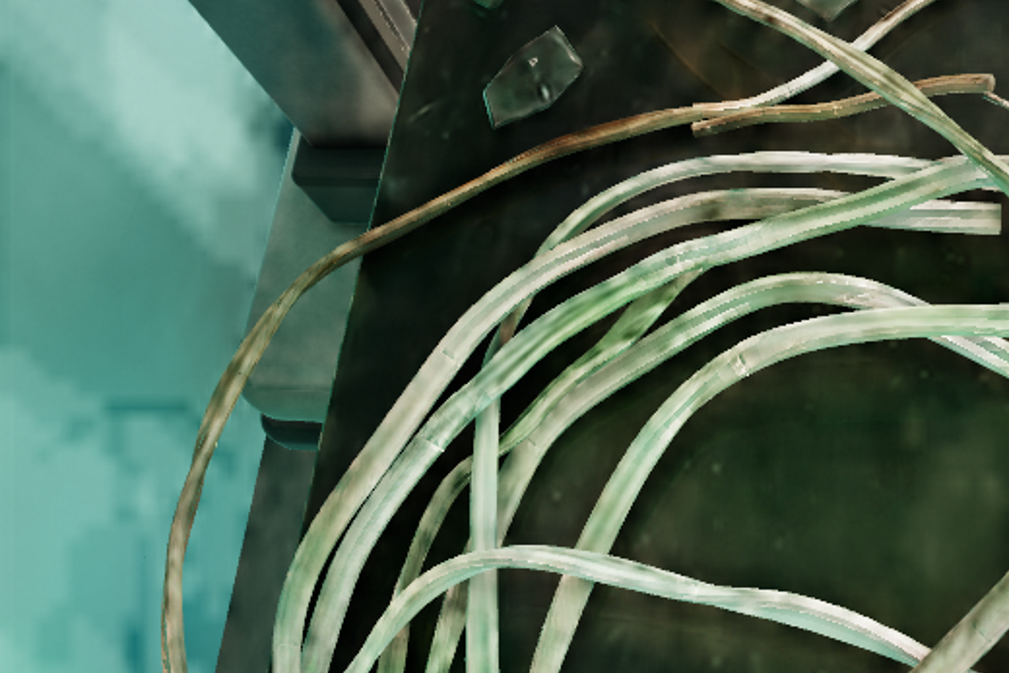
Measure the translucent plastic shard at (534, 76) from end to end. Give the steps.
Actual size ≈ 3.4 cm
Edge pixels: (488, 112), (573, 48)
Size in the image = √((573 − 488)² + (112 − 48)²) = 106 px
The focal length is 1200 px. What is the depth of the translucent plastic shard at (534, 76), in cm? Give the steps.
Distance from the camera = focal length × actual size / size in the image = 1200 × 3.4 / 106 = 38.5 cm
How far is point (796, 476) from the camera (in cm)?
31.6
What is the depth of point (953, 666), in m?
0.26
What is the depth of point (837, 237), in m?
0.34
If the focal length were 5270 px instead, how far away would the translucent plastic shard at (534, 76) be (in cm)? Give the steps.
Distance from the camera = focal length × actual size / size in the image = 5270 × 3.4 / 106 = 169.0 cm
